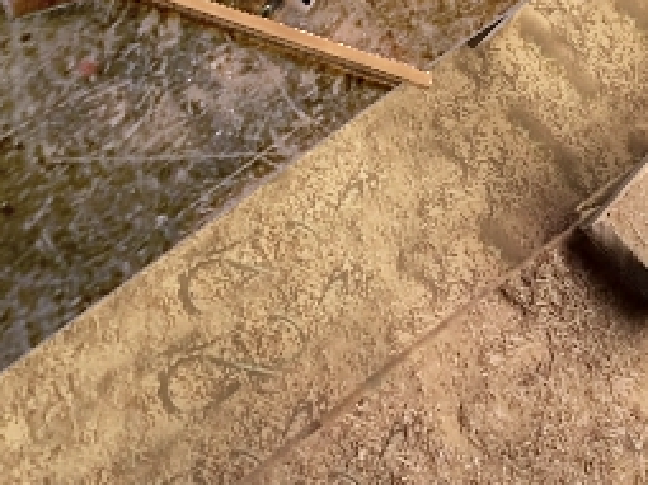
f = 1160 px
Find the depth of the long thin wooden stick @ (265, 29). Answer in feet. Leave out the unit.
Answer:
4.5
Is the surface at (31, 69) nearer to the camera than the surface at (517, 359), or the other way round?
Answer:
surface at (31, 69)
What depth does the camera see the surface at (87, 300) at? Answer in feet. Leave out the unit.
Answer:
4.3
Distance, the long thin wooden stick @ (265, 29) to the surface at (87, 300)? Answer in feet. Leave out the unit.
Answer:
1.3
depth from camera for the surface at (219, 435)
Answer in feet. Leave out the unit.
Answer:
6.8
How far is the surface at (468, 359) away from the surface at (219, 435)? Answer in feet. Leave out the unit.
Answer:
1.6
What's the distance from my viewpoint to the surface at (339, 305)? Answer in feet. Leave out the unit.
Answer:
7.1
